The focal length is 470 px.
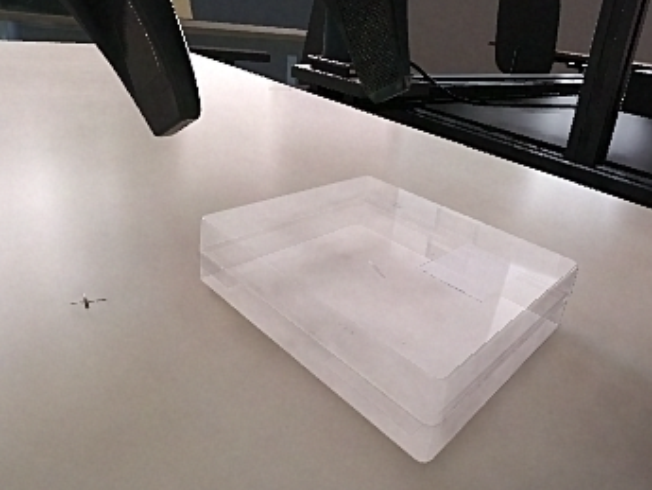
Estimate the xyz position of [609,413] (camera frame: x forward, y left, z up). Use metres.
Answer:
(0.140, -0.086, -0.049)

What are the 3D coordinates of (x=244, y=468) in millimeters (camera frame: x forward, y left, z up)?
(124, 17, -50)

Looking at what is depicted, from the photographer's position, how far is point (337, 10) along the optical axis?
20.6 centimetres

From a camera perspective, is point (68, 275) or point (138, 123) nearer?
point (68, 275)

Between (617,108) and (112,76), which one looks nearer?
(617,108)

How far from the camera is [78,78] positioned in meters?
0.515

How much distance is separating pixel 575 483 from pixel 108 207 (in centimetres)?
22.1

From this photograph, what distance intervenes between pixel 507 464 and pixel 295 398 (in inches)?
2.30

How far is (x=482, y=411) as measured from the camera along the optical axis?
14.0 centimetres

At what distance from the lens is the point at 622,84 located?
0.389 meters

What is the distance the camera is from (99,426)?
134 millimetres

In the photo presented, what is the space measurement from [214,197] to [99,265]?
7.8cm

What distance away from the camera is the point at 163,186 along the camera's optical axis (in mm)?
272

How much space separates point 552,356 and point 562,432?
0.033m

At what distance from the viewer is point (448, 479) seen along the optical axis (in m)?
0.122

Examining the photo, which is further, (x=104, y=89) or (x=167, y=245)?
(x=104, y=89)

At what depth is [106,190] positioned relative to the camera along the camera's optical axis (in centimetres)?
26.3
